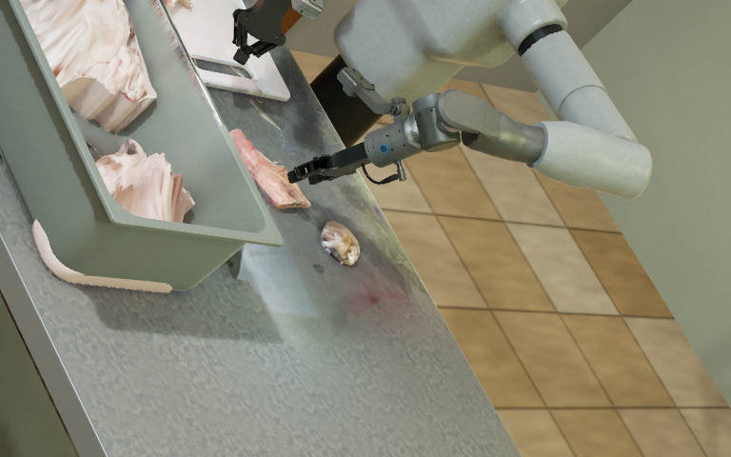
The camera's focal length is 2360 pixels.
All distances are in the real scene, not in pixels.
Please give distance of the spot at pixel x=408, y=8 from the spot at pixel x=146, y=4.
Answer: 0.61 m
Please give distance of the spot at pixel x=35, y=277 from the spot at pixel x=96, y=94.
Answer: 0.39 m
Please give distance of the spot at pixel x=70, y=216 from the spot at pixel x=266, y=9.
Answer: 0.67 m
